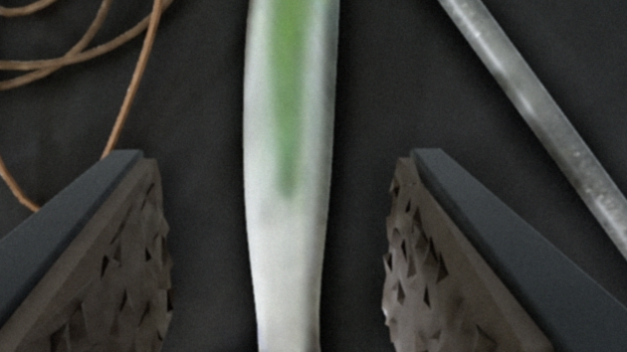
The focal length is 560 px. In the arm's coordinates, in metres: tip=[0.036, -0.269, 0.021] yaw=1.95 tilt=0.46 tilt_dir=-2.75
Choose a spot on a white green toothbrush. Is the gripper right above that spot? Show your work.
White green toothbrush: pixel (285, 102)
Where the gripper would land: (279, 241)
Offset right in the image ≈ 0.001 m
Offset up in the image ≈ 0.023 m
Image right, in the arm's axes = (cos(yaw), sin(yaw)) = (cos(1.95), sin(1.95)) = (-0.370, 0.929)
Image up, in the arm's axes = (-sin(yaw), cos(yaw)) = (-0.929, -0.370)
Move = offset right × image right + offset up × image up = 0.001 × (-0.370, 0.929) + 0.023 × (-0.929, -0.370) = (-0.022, -0.008) m
Target = tip + move = (0.036, -0.269) + (-0.022, -0.008) = (0.014, -0.277) m
Length of the move = √((-0.022)² + (-0.008)²) = 0.023 m
Lined up (within 0.02 m)? 0.023 ≥ 0.02, so no
